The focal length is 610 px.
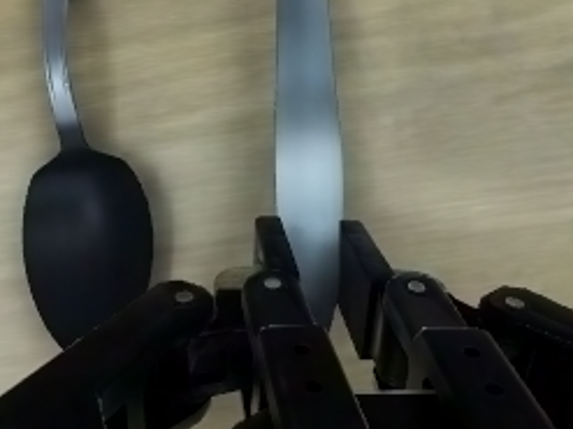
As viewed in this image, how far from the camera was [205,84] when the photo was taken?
20.1 cm

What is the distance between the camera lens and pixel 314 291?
6.57 inches

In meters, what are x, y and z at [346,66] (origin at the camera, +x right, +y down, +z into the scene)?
(0.019, -0.050, 0.208)

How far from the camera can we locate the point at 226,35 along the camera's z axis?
0.667 feet

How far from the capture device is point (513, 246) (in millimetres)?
210

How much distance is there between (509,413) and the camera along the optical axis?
9.0 cm

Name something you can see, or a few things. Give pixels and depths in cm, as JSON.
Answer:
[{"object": "metal cutlery", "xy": [312, 119], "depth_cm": 17.3}, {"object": "tablespoon", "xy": [68, 272], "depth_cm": 18.6}]

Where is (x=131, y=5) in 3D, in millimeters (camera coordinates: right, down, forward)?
(-54, -71, 200)

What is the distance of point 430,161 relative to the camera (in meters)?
0.209

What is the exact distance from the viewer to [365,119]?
0.679ft

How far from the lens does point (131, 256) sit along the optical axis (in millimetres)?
185
